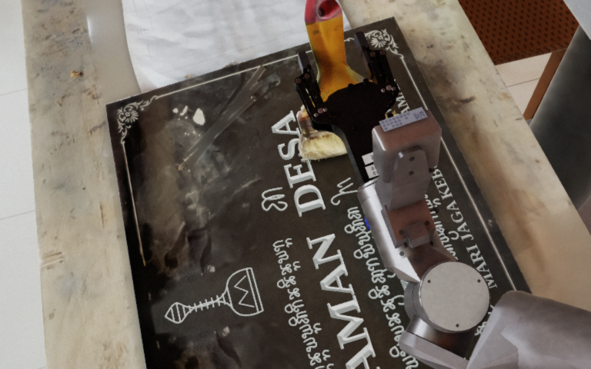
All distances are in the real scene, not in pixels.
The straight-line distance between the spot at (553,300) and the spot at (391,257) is 13.6cm.
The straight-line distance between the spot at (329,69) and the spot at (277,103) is 14.8cm.
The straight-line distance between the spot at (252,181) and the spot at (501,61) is 64.5cm.
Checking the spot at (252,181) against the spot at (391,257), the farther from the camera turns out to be the spot at (252,181).
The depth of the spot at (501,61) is 108.7cm.
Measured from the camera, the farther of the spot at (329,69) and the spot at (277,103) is the spot at (277,103).
